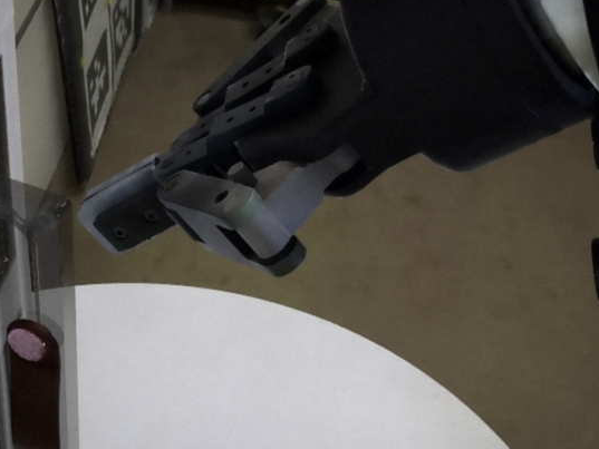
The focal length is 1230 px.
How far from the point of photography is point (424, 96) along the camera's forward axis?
319mm

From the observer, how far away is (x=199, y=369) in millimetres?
1359

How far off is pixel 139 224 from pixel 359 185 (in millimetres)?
93

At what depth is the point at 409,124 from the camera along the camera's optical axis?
0.33 m

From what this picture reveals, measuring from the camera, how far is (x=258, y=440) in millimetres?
1295

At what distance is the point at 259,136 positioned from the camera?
0.35 meters

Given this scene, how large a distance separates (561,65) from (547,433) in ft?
6.69

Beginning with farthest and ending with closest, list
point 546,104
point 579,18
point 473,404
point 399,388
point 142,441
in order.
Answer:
1. point 473,404
2. point 399,388
3. point 142,441
4. point 546,104
5. point 579,18

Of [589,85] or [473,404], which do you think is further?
[473,404]

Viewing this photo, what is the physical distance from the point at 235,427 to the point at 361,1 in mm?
1024

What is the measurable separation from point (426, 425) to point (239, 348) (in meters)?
0.23

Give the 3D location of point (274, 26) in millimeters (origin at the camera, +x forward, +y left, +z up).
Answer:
(412, 8, 67)

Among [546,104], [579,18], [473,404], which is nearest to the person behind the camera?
[579,18]

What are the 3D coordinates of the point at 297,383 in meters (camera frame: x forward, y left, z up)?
(1.357, 0.002, -0.177)

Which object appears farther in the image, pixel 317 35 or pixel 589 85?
pixel 317 35

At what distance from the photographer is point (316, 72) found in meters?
0.35

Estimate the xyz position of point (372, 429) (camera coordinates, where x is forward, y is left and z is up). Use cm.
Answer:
(132.0, -7.8, -22.1)

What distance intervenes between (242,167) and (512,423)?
202.4 centimetres

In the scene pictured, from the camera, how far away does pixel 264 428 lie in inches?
51.48

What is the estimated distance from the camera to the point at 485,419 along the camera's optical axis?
228.1cm

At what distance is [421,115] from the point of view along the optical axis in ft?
1.06

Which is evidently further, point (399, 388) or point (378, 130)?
point (399, 388)

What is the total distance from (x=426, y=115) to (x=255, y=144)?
55mm
